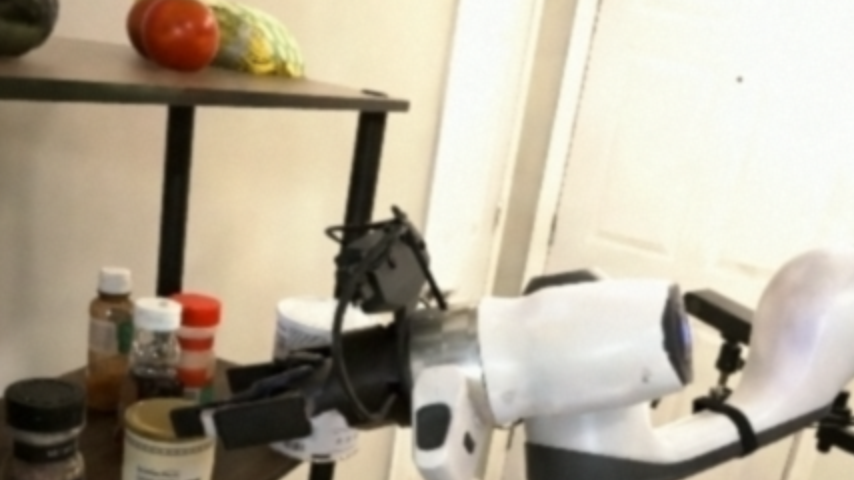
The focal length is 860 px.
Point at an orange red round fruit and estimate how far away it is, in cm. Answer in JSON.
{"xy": [189, 47], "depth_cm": 64.0}
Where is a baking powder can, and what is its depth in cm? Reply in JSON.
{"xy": [159, 469], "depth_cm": 65.0}
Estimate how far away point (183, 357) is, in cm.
84.4
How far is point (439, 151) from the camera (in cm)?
211.5
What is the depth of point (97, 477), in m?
0.759
